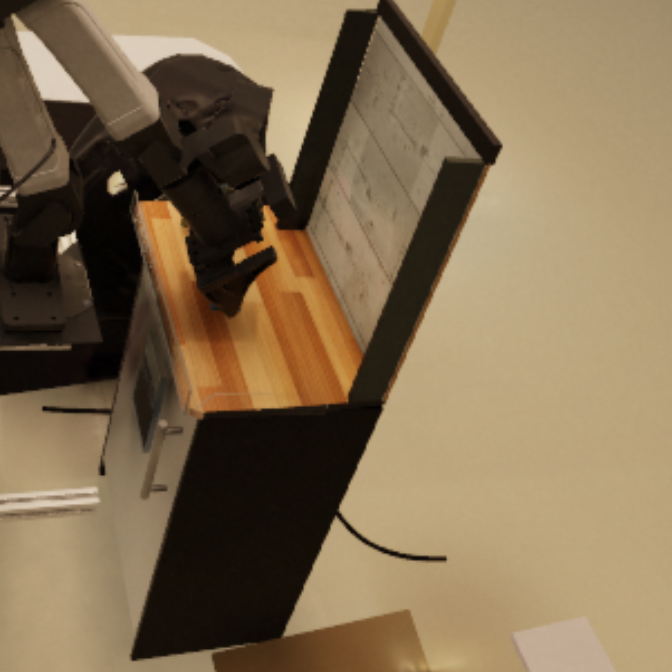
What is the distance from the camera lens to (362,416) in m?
1.24

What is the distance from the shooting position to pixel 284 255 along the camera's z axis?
1.39 m

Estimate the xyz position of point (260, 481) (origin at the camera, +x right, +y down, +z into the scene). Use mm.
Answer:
(-96, 181, 1265)

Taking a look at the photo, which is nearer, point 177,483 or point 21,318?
point 21,318

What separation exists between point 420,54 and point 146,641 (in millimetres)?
906

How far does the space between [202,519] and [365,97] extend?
576 millimetres

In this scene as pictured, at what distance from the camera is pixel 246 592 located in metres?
1.45

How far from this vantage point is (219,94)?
1.67 metres

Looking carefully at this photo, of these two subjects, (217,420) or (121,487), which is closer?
(217,420)

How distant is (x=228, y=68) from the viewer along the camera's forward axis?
5.926 ft

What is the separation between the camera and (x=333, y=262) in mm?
1356

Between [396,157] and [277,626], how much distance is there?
760mm

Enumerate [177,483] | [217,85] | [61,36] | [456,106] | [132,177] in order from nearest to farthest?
[61,36] < [456,106] < [177,483] < [132,177] < [217,85]

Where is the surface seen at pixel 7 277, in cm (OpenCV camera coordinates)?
(-38.0, -6.7, 114.3)

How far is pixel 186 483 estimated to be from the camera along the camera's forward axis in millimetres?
1221

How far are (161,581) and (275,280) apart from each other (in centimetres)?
43.0

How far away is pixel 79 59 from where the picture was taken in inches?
38.22
